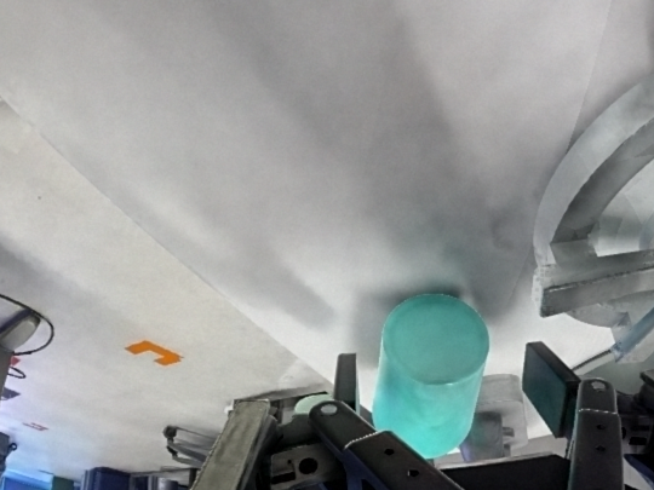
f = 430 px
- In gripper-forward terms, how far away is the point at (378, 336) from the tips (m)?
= 0.020
